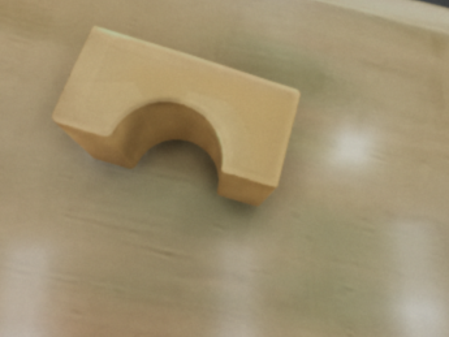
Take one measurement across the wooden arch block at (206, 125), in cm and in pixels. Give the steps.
Real size: about 7.5 cm
Edge pixels: (66, 83), (286, 150)
Apparent size = sqrt((286 - 66)^2 + (150 - 83)^2) = 230 px
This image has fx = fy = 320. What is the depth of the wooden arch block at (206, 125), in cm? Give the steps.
Distance from the camera = focal length * real size / apparent size = 320 * 7.5 / 230 = 10.4 cm
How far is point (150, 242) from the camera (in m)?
0.130
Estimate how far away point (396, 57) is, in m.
0.167
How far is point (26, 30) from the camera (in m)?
0.147
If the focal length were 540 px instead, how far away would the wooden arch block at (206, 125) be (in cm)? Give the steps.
Distance from the camera = focal length * real size / apparent size = 540 * 7.5 / 230 = 17.6 cm
